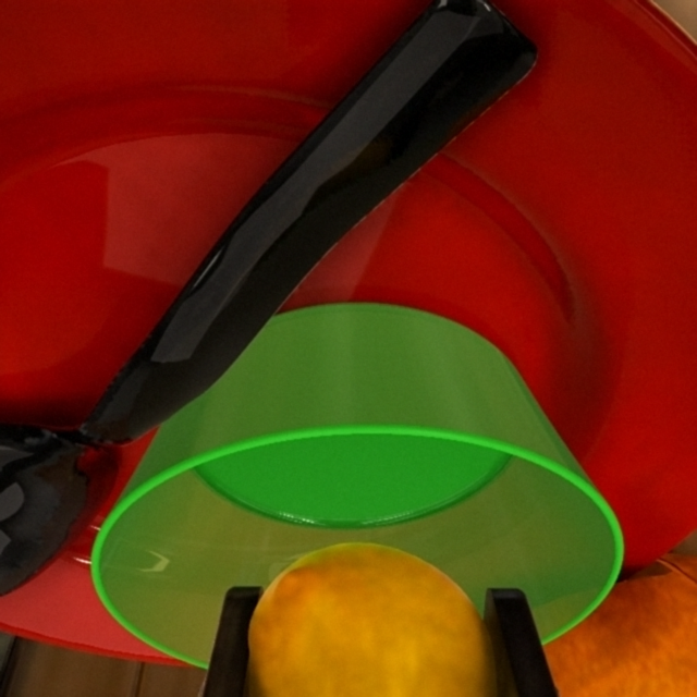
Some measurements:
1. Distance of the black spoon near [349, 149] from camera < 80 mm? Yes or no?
no
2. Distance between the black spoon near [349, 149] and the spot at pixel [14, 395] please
It comes to 124 mm.
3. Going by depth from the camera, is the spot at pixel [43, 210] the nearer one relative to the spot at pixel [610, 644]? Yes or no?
yes
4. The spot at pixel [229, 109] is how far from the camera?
Maybe 131 mm.
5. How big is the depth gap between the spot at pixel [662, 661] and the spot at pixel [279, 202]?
72 mm.
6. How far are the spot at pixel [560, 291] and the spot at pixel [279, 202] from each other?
approx 72 mm
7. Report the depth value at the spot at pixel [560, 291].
Somewhere near 162 mm.
